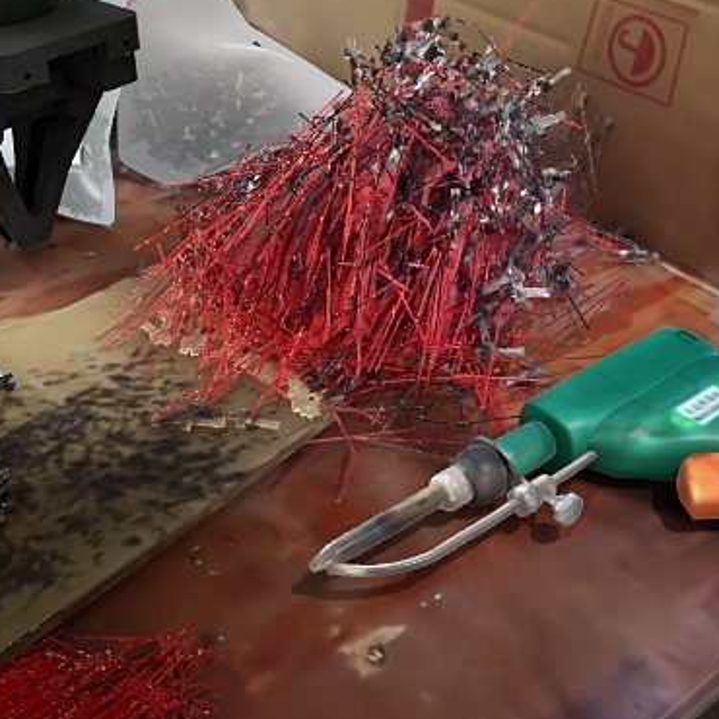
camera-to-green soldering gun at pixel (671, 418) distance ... 36.2 cm.
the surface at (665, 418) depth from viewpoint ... 36.1 cm.
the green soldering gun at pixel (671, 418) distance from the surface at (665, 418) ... 0.2 cm.
